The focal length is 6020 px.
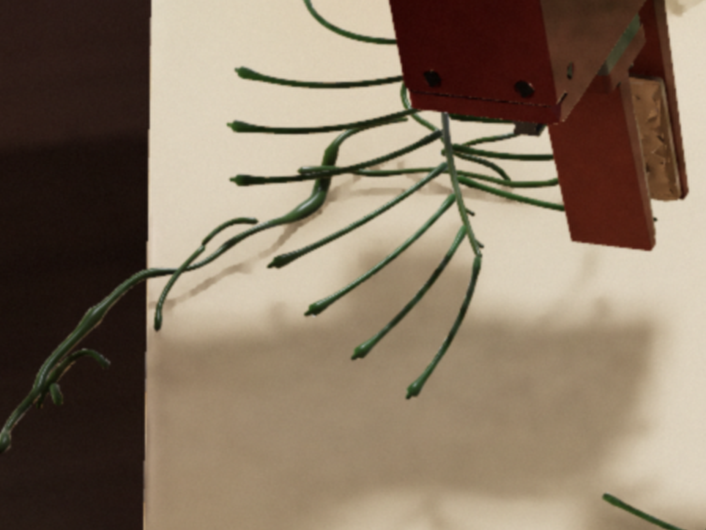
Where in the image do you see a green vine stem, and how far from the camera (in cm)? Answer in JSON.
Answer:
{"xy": [320, 183], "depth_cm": 180.7}

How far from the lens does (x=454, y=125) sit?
72.12 inches

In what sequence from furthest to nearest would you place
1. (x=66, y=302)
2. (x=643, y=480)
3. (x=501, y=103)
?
(x=66, y=302)
(x=643, y=480)
(x=501, y=103)

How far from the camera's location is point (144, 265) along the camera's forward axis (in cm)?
283.9

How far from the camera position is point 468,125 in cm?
183.1

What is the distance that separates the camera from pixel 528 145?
181.6 cm

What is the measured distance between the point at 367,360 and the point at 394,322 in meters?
0.139

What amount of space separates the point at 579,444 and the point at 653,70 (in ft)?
0.438

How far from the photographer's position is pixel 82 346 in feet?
9.397

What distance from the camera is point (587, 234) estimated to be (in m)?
1.614

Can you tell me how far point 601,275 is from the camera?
175.4cm

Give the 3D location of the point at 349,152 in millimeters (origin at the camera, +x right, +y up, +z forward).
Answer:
(-1, 34, 1829)

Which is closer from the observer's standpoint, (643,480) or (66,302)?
(643,480)

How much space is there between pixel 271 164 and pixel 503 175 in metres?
0.077

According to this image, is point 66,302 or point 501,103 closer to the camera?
point 501,103

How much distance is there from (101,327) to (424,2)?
4.448 feet

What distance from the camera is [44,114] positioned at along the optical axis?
109.84 inches

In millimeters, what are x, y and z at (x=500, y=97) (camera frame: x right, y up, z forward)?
(37, 42, 1521)
